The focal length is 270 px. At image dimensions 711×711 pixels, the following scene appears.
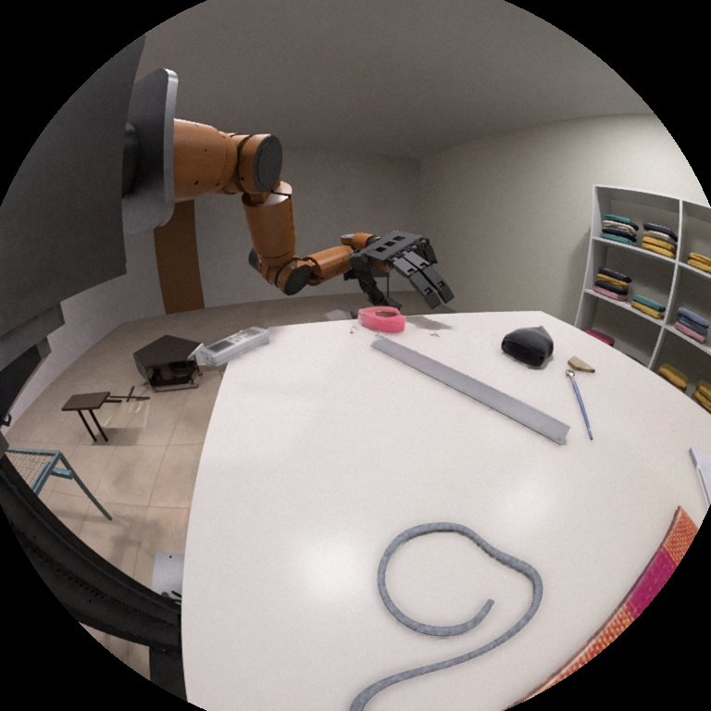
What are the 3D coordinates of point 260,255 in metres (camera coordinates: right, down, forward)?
(-0.226, -0.237, 0.575)

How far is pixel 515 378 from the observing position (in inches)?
14.06

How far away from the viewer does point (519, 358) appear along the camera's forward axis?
397 mm

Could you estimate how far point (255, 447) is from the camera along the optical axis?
0.240 metres

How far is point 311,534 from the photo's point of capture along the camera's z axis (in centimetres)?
16.2

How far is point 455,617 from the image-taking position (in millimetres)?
98

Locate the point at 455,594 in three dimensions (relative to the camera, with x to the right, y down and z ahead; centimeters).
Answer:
(6.5, 15.6, 11.4)

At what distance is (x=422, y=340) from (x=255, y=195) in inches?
16.79

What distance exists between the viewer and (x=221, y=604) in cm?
10.1

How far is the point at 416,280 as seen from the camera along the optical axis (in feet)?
1.682

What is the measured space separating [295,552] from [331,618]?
56 mm

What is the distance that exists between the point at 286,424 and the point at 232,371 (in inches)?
6.15

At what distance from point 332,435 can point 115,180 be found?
32.2cm

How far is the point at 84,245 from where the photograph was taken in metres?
0.105

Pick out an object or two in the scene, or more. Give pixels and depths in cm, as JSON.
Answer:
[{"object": "pink tape roll", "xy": [373, 322], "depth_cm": 50.7}, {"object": "grey string", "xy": [485, 608], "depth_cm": 9.7}, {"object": "grey ruler", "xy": [432, 367], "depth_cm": 36.4}]

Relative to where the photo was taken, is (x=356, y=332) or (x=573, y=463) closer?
(x=573, y=463)

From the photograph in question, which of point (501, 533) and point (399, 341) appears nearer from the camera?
point (501, 533)

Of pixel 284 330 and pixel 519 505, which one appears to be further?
pixel 284 330
